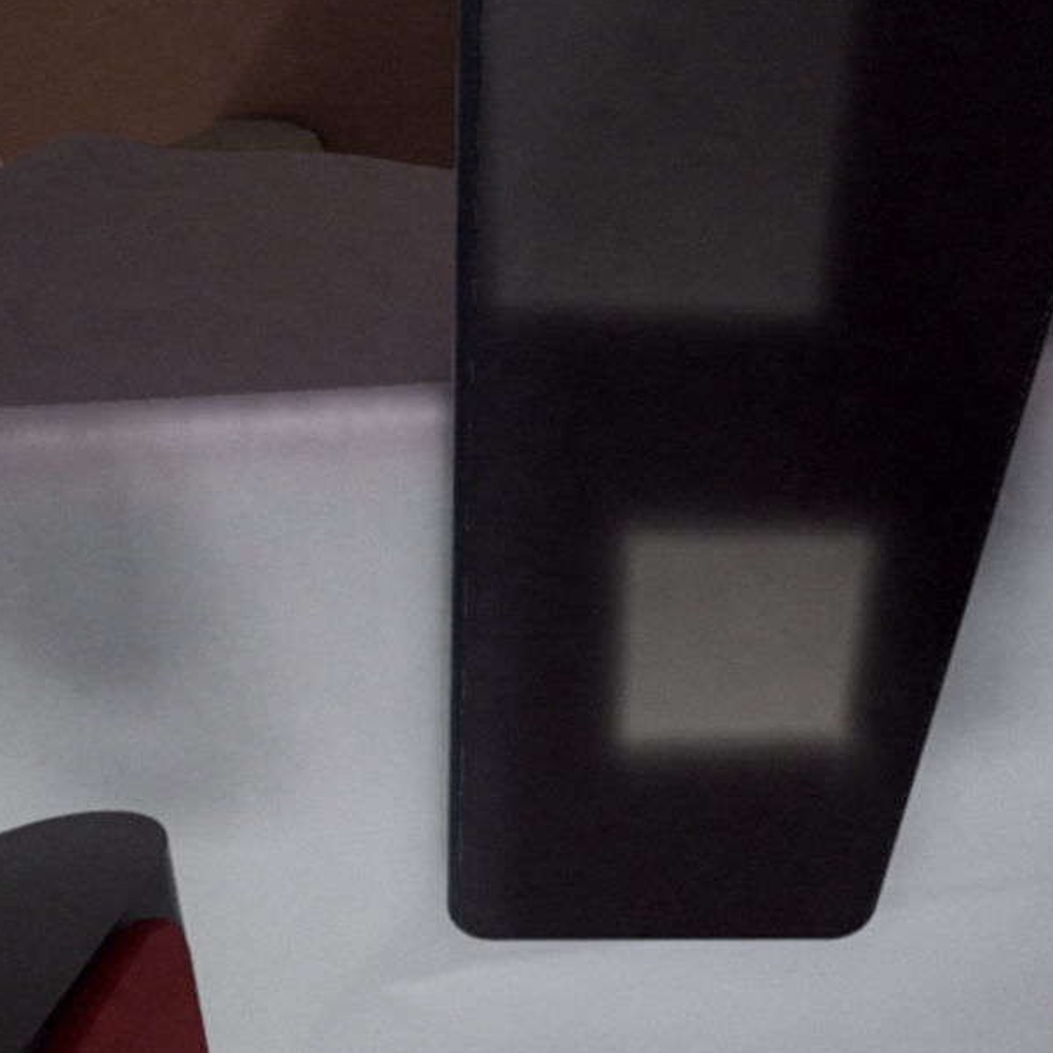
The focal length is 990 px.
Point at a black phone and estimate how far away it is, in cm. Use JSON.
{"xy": [888, 65], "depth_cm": 10.6}
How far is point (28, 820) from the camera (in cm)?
15.7
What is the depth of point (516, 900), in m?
0.160
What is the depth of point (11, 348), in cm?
14.6
